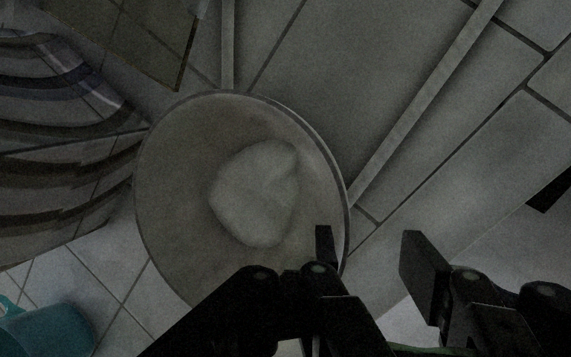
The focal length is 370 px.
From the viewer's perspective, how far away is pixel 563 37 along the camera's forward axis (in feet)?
0.543

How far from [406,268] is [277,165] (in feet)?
0.308

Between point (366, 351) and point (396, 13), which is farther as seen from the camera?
point (396, 13)

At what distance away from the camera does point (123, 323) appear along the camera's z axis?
333mm

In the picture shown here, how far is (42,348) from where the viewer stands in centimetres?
30.1

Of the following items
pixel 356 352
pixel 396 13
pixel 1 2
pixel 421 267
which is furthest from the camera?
pixel 1 2

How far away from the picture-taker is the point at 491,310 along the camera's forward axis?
0.093 metres

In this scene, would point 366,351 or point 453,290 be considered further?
point 453,290

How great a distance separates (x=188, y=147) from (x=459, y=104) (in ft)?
0.477

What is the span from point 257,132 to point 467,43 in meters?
0.112

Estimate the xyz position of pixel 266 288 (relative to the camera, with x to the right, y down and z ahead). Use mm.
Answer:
(-6, 32, 108)

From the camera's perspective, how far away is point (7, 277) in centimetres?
39.7

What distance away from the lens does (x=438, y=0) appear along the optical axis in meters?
0.179

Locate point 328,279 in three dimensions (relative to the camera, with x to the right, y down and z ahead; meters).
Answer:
(0.013, 0.031, 0.113)

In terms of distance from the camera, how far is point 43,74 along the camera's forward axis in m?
0.228

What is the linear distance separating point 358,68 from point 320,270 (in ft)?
0.404

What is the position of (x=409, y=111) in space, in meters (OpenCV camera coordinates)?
(0.061, -0.034, 0.189)

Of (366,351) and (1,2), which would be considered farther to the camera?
(1,2)

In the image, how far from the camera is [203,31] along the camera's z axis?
229 millimetres

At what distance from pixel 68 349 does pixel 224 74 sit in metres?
0.290

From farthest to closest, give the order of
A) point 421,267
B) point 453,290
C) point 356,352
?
point 421,267 > point 453,290 > point 356,352

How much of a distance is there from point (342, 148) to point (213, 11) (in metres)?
0.115

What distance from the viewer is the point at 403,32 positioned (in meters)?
0.187
